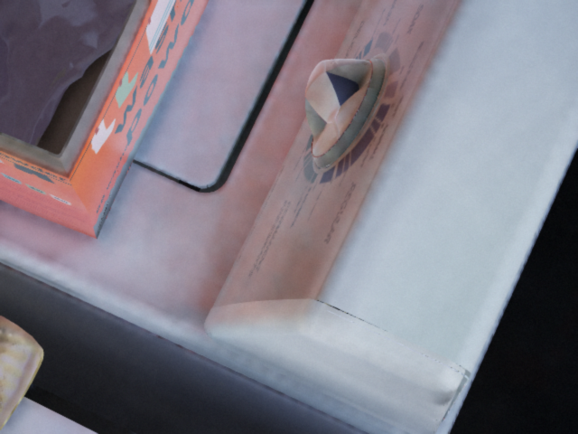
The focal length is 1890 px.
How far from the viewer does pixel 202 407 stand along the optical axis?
1372 millimetres

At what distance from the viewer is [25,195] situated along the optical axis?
103.7 cm

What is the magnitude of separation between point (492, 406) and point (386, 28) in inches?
40.28

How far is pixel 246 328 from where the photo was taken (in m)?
0.970

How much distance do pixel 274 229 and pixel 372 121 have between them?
96 mm

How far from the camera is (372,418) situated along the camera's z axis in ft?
3.460

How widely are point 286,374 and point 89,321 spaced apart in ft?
0.592

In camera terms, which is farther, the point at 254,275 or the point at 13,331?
the point at 13,331

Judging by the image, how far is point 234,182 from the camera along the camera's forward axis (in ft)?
3.564

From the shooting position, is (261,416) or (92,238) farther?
(261,416)

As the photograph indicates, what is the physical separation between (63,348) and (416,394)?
563mm

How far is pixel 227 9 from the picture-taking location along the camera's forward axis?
1108 millimetres

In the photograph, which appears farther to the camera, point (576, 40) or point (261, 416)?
point (261, 416)

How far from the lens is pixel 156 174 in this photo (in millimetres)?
1089

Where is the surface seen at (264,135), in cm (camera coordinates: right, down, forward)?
(-1.4, -4.7, 109.2)

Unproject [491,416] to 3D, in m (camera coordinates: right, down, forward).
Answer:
(0.212, 0.208, 1.970)

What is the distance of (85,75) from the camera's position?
43.09 inches
